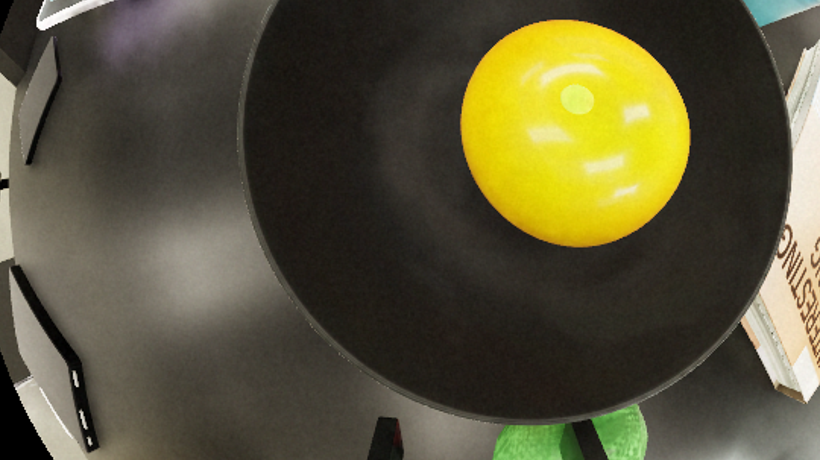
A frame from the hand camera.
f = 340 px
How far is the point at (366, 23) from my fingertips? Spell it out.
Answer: Fifteen centimetres.
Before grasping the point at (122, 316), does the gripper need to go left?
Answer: Yes.
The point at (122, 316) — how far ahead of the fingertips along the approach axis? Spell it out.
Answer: Six centimetres.
